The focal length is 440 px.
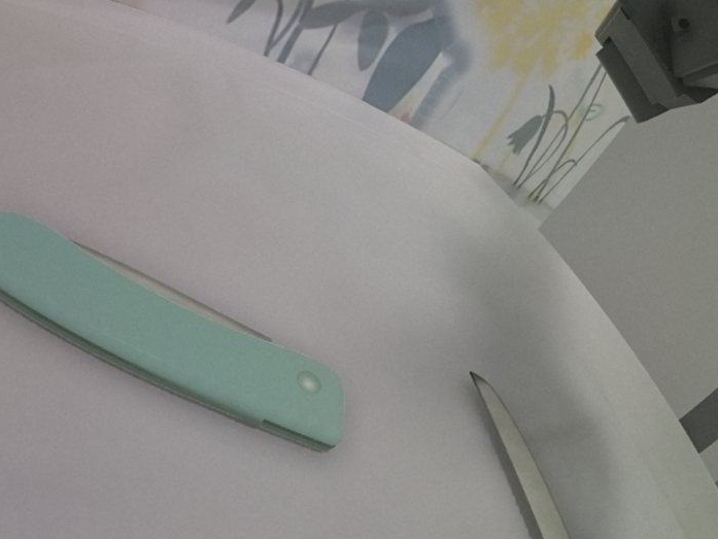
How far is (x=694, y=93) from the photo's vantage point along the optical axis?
0.844 feet

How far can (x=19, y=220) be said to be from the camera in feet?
0.267

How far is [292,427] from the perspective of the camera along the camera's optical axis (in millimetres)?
92

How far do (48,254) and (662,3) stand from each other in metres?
0.405

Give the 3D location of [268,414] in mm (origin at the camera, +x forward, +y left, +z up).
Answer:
(90, 19, -31)

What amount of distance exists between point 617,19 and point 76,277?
0.403m

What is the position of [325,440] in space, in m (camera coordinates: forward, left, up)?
(0.095, 0.007, -0.039)

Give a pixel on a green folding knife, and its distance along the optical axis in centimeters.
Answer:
(230,378), 8.9 centimeters

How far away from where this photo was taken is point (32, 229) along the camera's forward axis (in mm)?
82

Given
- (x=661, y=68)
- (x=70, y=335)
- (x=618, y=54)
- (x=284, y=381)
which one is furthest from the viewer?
(x=618, y=54)

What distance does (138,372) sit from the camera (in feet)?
0.270

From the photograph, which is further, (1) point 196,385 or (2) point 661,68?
(2) point 661,68

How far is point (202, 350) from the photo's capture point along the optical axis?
0.090 meters

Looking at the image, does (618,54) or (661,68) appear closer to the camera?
(661,68)

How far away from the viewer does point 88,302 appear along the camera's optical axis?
80 millimetres

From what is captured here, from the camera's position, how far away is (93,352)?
0.080 metres

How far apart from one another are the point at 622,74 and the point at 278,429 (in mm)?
448
